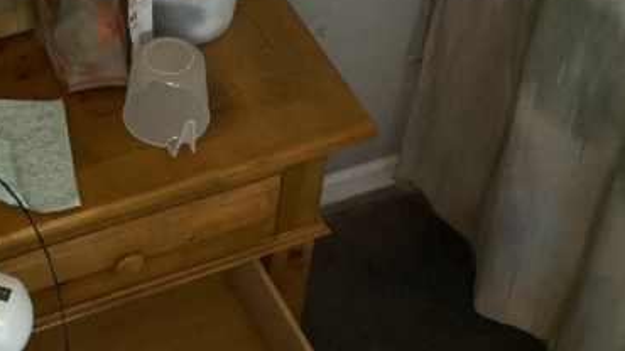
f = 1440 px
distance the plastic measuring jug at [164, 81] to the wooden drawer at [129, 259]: 31 centimeters
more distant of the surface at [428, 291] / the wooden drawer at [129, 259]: The surface at [428, 291]
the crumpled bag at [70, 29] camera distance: 209 centimeters
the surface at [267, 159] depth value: 213 centimeters
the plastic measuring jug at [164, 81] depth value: 205 centimeters
